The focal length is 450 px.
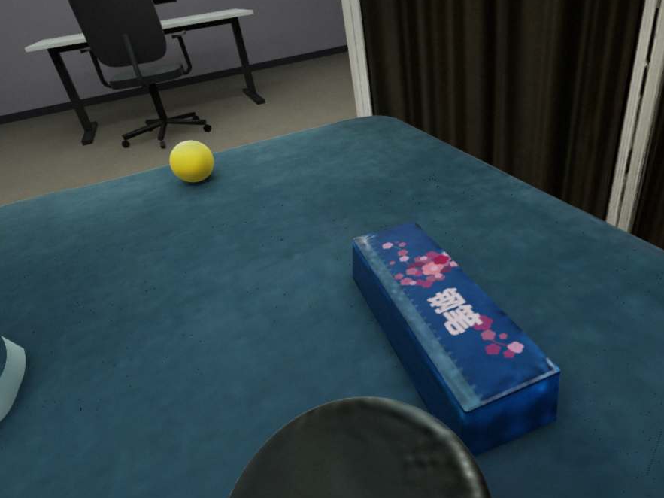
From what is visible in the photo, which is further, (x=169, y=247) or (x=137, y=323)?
(x=169, y=247)

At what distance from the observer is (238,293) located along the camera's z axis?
1.153 ft

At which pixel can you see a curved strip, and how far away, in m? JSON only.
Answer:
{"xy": [2, 396], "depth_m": 0.288}

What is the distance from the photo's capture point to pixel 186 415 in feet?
0.863

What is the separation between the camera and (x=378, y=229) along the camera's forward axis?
1.301 ft

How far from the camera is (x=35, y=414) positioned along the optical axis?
285 millimetres

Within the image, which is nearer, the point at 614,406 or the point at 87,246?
the point at 614,406

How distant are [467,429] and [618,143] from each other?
878mm

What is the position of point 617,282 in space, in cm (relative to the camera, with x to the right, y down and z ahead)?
(19.2, 2.2, 28.7)

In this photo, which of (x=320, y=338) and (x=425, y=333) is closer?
(x=425, y=333)

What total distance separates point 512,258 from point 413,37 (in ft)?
1.980

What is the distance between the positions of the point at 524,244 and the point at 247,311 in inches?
8.56

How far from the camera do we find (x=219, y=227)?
0.450 metres

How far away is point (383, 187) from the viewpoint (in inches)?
18.33

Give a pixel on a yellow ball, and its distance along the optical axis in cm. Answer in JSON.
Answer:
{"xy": [191, 159], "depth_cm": 53.2}

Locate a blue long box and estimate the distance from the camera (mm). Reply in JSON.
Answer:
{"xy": [455, 328], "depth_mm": 230}

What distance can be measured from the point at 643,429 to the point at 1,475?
1.059 ft

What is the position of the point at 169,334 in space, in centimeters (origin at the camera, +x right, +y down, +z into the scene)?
(-11.2, 5.9, 32.5)

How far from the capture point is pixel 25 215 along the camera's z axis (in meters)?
0.558

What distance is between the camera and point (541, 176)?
2.962 ft
